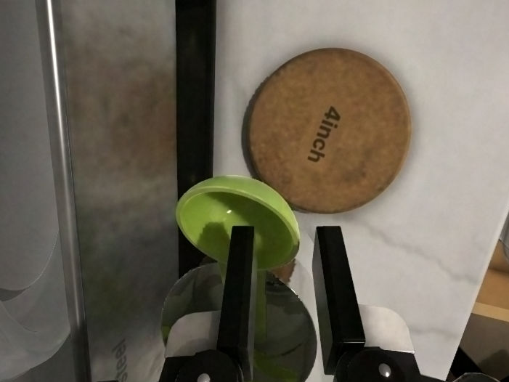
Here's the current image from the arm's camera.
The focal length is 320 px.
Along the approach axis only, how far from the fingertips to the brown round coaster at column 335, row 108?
4.4 in
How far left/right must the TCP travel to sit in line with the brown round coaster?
1.2 in to the right
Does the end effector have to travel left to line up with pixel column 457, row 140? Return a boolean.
False
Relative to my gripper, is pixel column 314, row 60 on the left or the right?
Right
